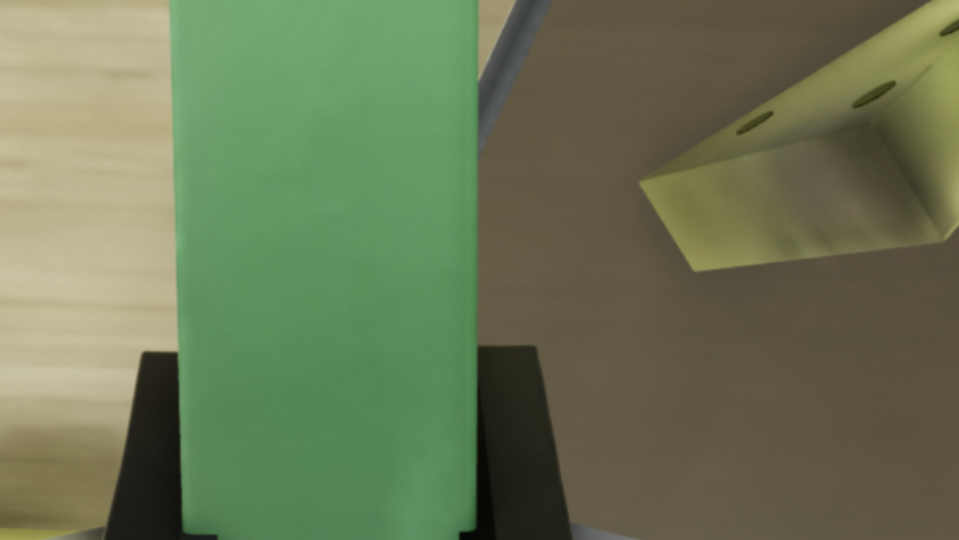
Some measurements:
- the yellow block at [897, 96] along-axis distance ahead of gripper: 0.12 metres
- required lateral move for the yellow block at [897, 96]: right
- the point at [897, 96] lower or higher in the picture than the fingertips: higher
